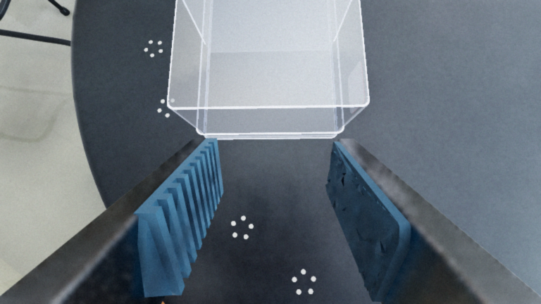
* **true distance the black metal stand @ <51, 39> to the spot at pixel <320, 300>:** 1188 mm
* **true distance the spot at pixel <402, 58> to the spot at pixel <303, 232>:** 154 mm
* **true distance the spot at pixel <427, 103> to the spot at pixel <353, 285>:** 141 mm
* **true distance the spot at pixel <113, 67> to the spot at pixel <455, 218>:** 279 mm
